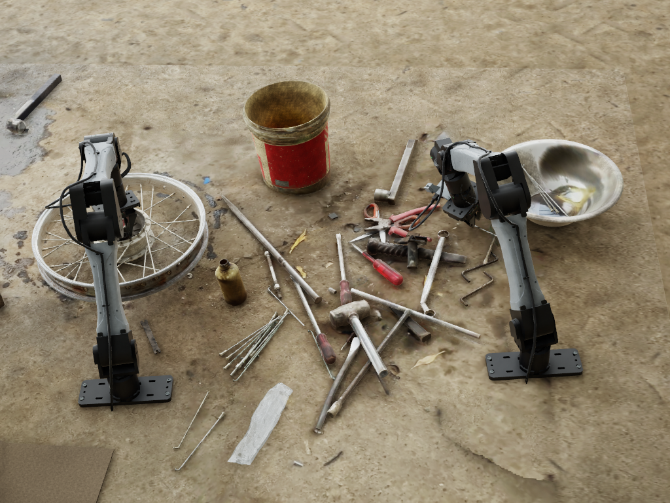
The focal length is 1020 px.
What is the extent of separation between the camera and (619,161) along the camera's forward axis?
2710 mm

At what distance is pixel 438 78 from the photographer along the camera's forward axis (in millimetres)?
3066

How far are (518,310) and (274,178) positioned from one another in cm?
81.9

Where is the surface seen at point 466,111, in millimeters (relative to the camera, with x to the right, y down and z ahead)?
(377, -402, 2918)

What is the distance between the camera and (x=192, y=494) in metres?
2.001

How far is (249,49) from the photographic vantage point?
325.6 centimetres

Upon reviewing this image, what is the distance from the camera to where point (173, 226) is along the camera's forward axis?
8.528 ft

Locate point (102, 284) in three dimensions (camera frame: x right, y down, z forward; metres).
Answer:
(-0.483, 0.069, 2.117)

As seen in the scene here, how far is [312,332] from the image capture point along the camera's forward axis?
230.5 centimetres

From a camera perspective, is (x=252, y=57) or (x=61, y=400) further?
(x=252, y=57)

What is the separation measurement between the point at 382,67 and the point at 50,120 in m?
1.009

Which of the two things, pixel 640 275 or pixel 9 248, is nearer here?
pixel 640 275

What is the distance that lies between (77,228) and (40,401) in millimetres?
400

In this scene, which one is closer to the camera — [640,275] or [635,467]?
[635,467]

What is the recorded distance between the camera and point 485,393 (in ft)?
7.033

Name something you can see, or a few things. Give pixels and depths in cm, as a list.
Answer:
- small bottle [237, 288]: 235.7 cm
- red handled pliers [386, 226]: 254.0 cm
- club hammer [339, 316]: 229.3 cm
- red pail [303, 133]: 252.4 cm
- red handled screwdriver [322, 341]: 225.4 cm

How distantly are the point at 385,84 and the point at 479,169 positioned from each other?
1036 mm

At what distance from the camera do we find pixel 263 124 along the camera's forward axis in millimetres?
2691
